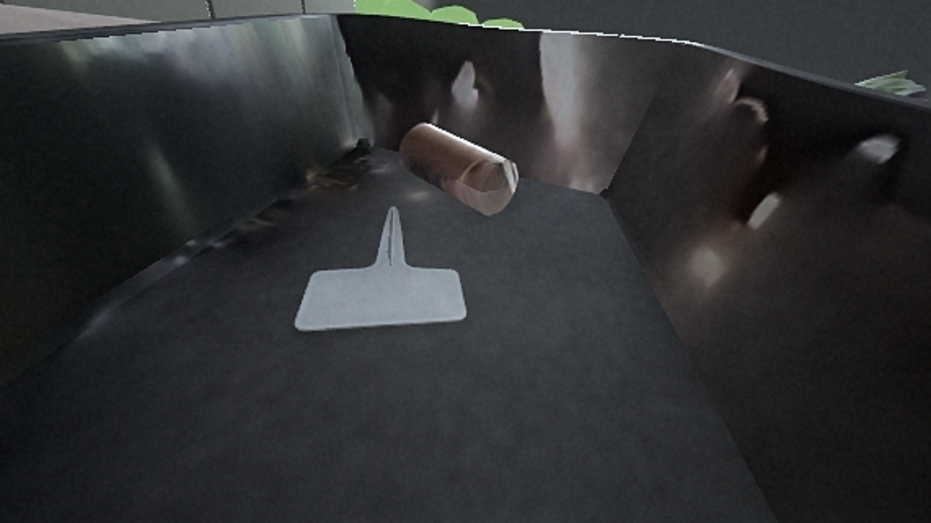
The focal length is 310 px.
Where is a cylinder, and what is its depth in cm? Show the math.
Pixel: (460, 158)
Opposite edges: (401, 139), (513, 195)
Size in pixels = sqrt((513 - 401)**2 + (195 - 139)**2) = 125 px
True size ~ 9.0 cm
Depth = focal length * true size / size in pixels = 310 * 9.0 / 125 = 22.3 cm
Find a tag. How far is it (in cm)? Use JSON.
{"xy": [323, 297], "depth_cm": 12.6}
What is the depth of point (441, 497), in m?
0.083
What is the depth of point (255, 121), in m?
0.169
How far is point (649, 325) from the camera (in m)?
0.156
